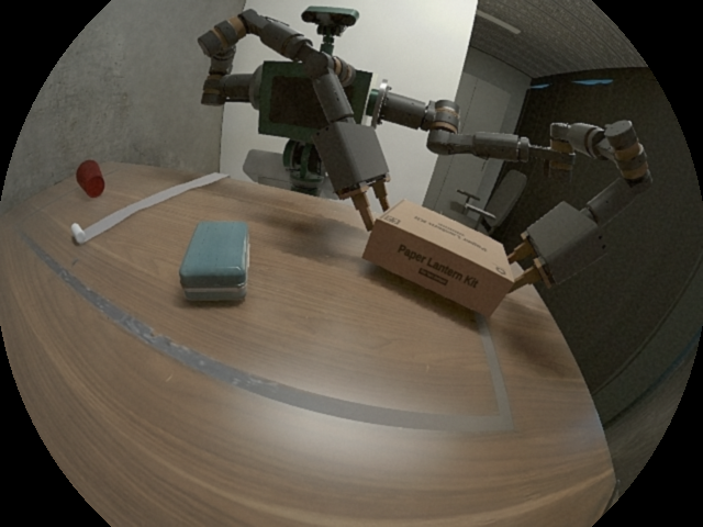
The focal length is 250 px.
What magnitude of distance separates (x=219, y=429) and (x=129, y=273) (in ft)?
0.786

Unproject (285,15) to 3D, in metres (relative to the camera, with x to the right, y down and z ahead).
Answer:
(-0.367, -1.366, 0.824)

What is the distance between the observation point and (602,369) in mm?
789

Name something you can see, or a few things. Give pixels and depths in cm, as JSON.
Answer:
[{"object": "red cup", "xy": [93, 179], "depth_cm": 32.4}, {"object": "brown cardboard package", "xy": [428, 257], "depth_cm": 30.9}, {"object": "blue case", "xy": [207, 270], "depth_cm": 21.8}, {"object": "white bandage", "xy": [107, 223], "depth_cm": 28.9}]

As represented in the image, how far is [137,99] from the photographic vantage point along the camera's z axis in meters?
0.586

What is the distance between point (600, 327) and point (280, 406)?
1760 millimetres

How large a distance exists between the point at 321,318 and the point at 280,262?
11.1cm

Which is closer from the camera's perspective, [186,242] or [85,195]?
[186,242]

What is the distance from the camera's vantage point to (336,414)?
0.179 m

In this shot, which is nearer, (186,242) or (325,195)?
(186,242)

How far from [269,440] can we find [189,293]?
169 millimetres

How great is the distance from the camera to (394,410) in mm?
191

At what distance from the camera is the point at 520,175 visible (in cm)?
164.1

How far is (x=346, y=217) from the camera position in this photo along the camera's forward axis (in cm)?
50.5

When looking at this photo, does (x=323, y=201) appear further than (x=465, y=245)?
Yes

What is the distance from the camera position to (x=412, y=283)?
0.362 meters

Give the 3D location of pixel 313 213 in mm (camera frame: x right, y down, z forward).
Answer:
(-77, -101, 487)

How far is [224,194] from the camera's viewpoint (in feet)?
1.567
